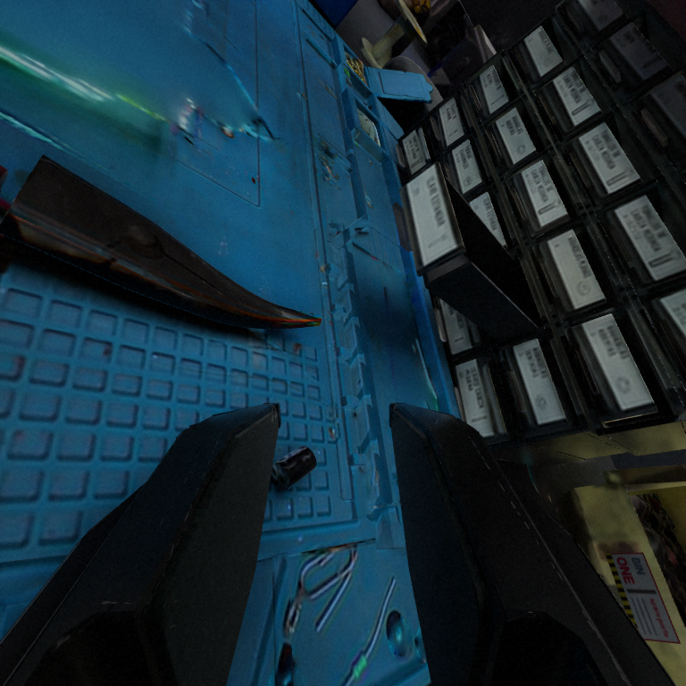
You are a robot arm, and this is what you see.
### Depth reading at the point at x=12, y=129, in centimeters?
9.8 centimeters

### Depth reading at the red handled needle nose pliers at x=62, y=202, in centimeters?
8.5 centimeters

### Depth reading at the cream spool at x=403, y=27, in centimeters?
38.4 centimeters

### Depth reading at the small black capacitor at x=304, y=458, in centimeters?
11.3 centimeters

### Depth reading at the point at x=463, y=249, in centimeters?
13.0 centimeters

